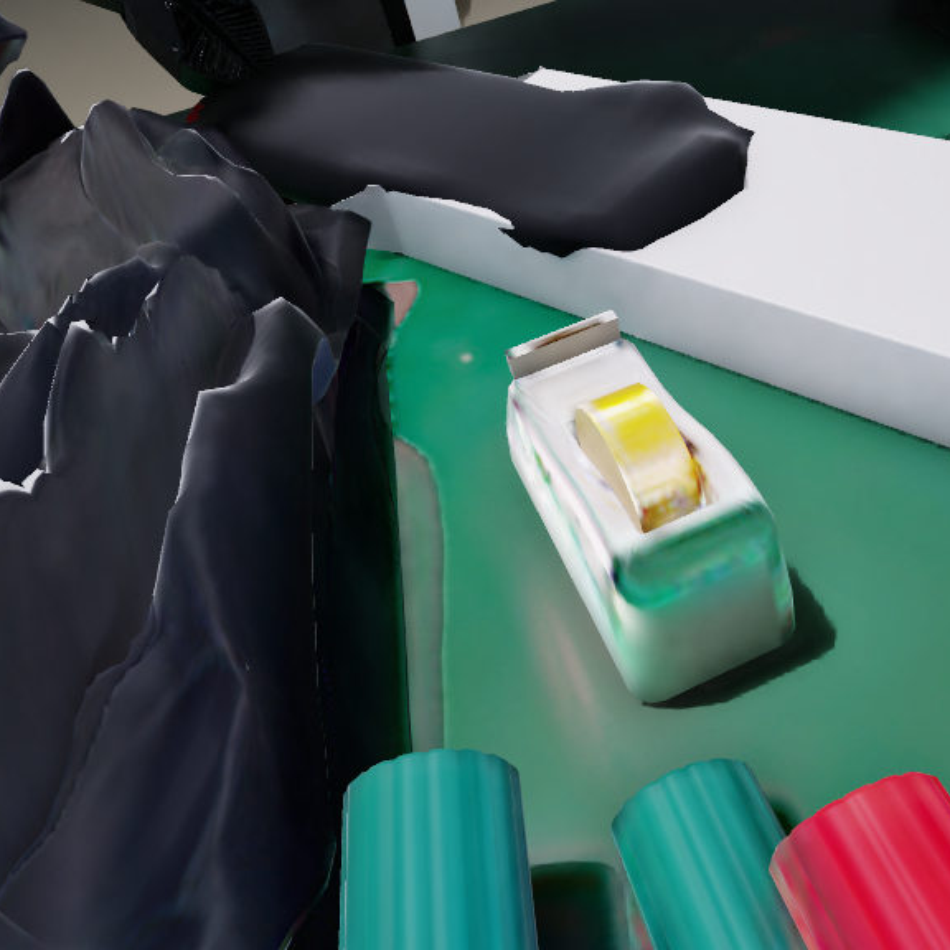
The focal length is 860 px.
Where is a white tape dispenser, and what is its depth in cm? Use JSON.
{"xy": [673, 624], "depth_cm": 22.4}
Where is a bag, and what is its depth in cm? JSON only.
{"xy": [210, 700], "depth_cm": 18.6}
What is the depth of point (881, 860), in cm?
14.7
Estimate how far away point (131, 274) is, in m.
0.26
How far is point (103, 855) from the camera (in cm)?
17.5
